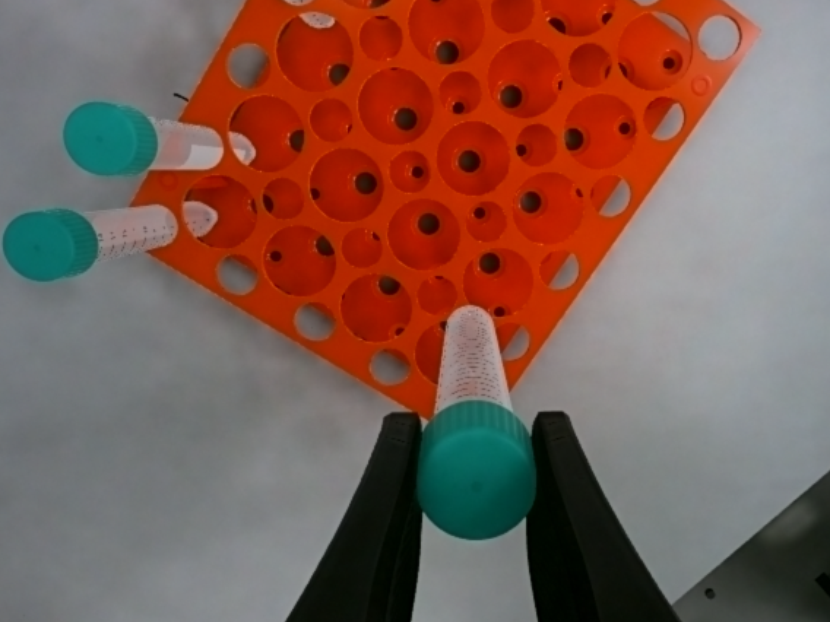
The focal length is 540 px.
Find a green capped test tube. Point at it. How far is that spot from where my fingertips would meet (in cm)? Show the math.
Where the fingertips would meet: pixel (475, 440), depth ≈ 10.3 cm
Green capped test tube: pixel (127, 229), depth ≈ 18.3 cm
Forward = object depth - fingertip depth = 18.3 - 10.3 = 8.0 cm
Right of the fingertips ≈ -11.6 cm
Down from the fingertips ≈ -4.5 cm
Distance = sqrt(forward^2 + right^2 + down^2) = sqrt(8.0^2 + (-11.6)^2 + (-4.5)^2) = 14.8 cm
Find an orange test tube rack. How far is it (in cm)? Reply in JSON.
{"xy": [507, 25], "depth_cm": 25.2}
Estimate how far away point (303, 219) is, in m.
0.216
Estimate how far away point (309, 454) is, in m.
0.293
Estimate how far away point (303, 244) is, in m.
0.265
